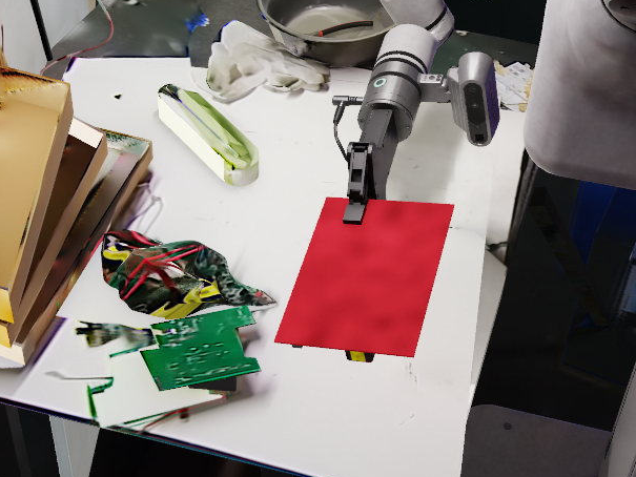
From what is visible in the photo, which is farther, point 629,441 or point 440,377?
point 629,441

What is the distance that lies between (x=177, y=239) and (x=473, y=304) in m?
0.31

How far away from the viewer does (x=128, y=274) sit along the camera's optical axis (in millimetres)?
1136

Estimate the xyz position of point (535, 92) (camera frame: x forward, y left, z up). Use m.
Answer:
(1.027, -0.184, 0.123)

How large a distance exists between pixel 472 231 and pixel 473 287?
0.275 feet

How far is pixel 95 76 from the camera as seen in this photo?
145.5 cm

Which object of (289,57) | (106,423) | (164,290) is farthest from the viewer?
(289,57)

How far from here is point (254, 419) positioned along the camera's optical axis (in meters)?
1.07

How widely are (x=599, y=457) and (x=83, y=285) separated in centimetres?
81.0

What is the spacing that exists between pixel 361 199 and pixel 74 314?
30.4cm

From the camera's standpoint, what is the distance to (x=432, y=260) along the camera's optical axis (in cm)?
106.8

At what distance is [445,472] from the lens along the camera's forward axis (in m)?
1.04

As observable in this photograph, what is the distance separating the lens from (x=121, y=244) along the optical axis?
1.18 meters

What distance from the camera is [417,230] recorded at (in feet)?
3.60

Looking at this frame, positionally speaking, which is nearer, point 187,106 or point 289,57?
point 187,106

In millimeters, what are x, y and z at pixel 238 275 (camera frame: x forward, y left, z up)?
(1208, 81, -38)

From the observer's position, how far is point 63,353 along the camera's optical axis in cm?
112.0
